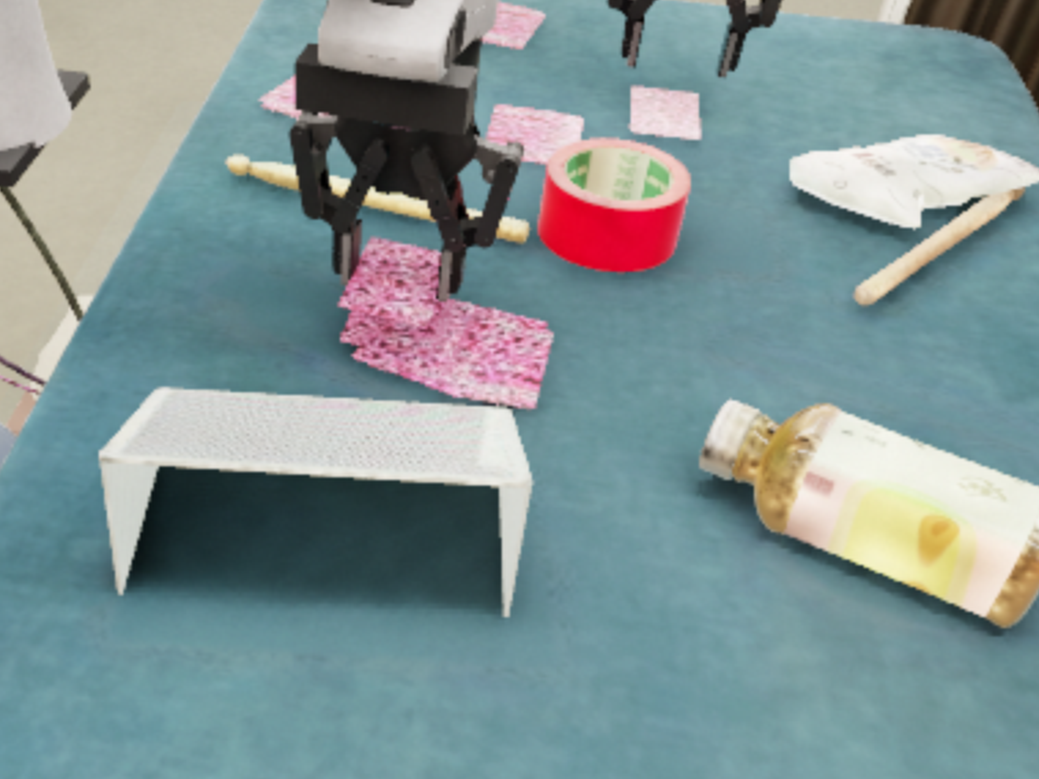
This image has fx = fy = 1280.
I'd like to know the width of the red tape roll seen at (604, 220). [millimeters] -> 97 mm
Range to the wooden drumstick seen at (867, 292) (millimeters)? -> 864 mm
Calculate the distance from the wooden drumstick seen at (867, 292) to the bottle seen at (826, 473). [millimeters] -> 262 mm
